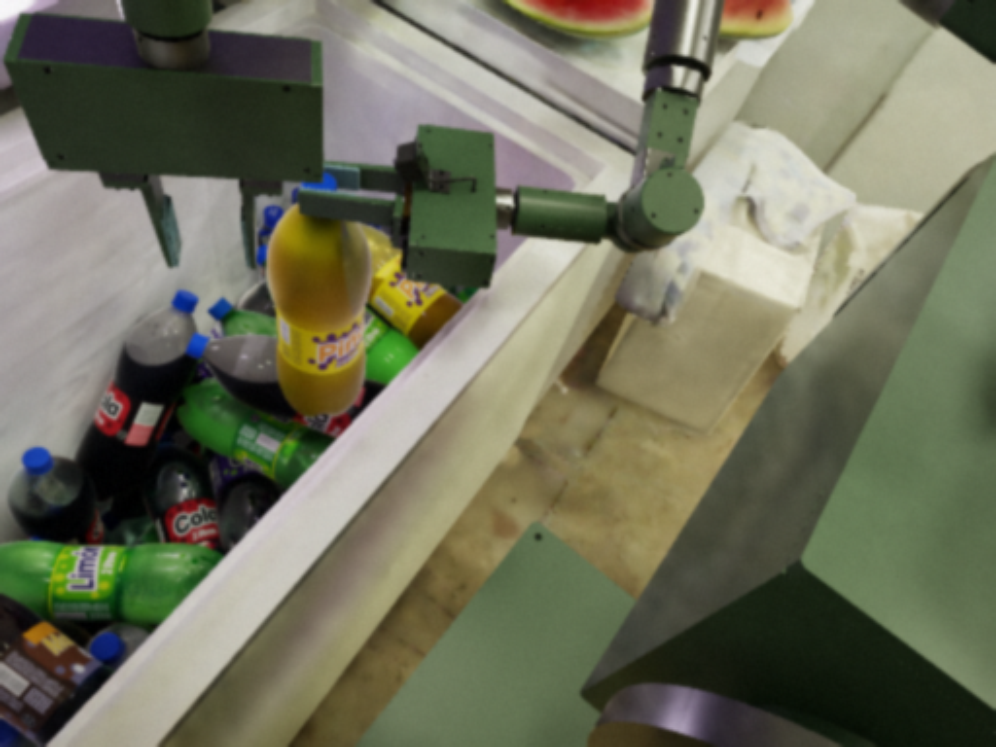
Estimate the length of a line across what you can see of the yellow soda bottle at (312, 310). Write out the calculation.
True size: about 8.3 cm
Endpoints: (276, 310), (363, 310)
Size in the image = 363 - 276 = 87 px
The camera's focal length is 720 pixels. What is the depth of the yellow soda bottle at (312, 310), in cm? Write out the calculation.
Distance = focal length * true size / size in the image = 720 * 8.3 / 87 = 68.7 cm
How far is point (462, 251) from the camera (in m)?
0.567
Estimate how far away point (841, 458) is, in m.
0.225
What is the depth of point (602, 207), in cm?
62.4
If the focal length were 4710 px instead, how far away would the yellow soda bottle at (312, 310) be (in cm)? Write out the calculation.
Distance = focal length * true size / size in the image = 4710 * 8.3 / 87 = 449.3 cm
